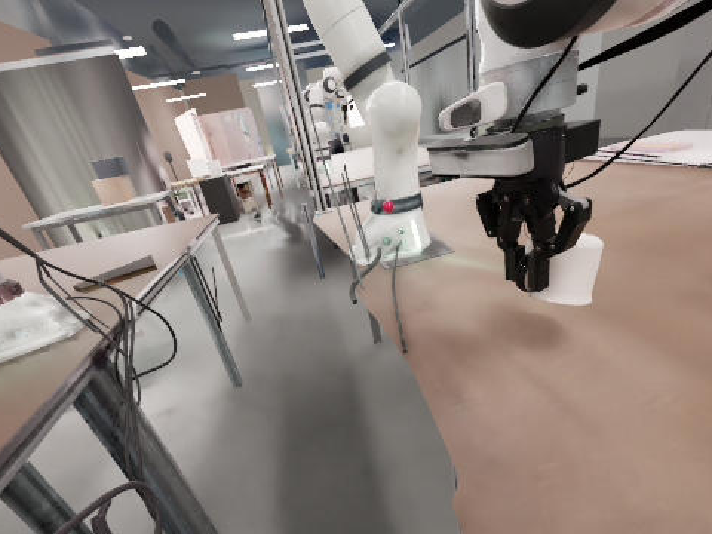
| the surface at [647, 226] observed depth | 72.5 cm |
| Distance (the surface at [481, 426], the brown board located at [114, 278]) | 113.6 cm |
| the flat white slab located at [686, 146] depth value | 129.0 cm |
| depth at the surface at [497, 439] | 33.6 cm |
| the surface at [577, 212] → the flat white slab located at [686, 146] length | 154.6 cm |
